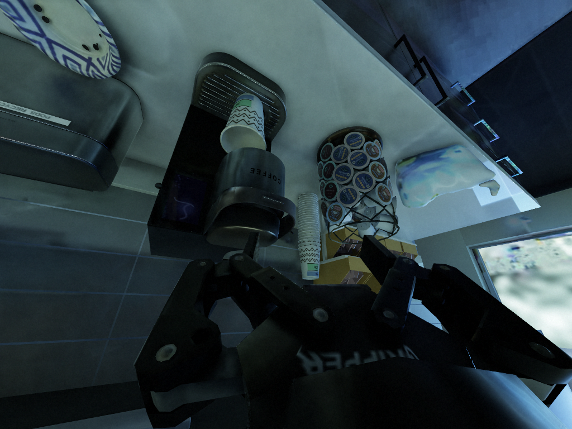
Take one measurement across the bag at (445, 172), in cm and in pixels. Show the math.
True span: about 13.6 cm
Opposite edges: (442, 148), (449, 193)
Span in the image = sqrt((449 - 442)^2 + (193 - 148)^2) = 46 px
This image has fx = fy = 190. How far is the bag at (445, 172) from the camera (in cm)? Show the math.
Distance from the camera = focal length * true span / span in the image = 190 * 13.6 / 46 = 56.2 cm
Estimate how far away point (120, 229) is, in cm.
56.7
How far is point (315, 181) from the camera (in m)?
0.741
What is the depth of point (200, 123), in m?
0.415
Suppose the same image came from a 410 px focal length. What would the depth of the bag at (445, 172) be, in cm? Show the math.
Distance from the camera = focal length * true span / span in the image = 410 * 13.6 / 46 = 121.2 cm
